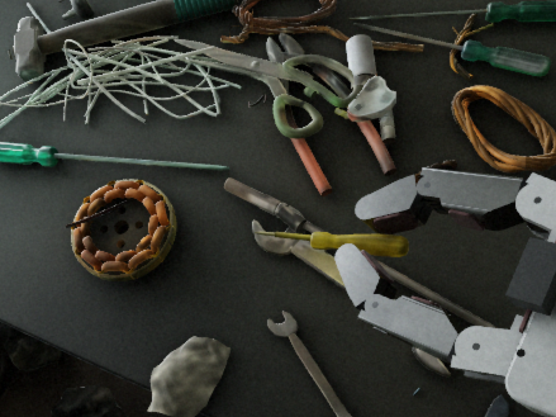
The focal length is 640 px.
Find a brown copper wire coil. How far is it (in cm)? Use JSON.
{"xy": [271, 23], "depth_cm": 73.0}
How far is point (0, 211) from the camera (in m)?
0.73
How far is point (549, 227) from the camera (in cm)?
42.4
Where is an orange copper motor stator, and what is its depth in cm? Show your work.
Position in the image: (138, 193)
Edge pixels: (78, 260), (169, 200)
Size in pixels = √((169 - 78)² + (260 - 200)²) = 109 px
Real size ≈ 11.2 cm
Depth = focal length × real size / size in pixels = 640 × 11.2 / 109 = 65.8 cm
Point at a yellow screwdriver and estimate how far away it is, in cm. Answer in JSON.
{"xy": [398, 249], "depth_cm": 51.6}
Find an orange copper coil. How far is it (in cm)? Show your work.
Position in the image: (524, 164)
Edge pixels: (459, 91), (547, 169)
Size in pixels = √((547 - 459)² + (169 - 91)²) = 118 px
Real size ≈ 11.6 cm
Depth = focal length × real size / size in pixels = 640 × 11.6 / 118 = 62.9 cm
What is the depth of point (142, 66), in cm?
74.7
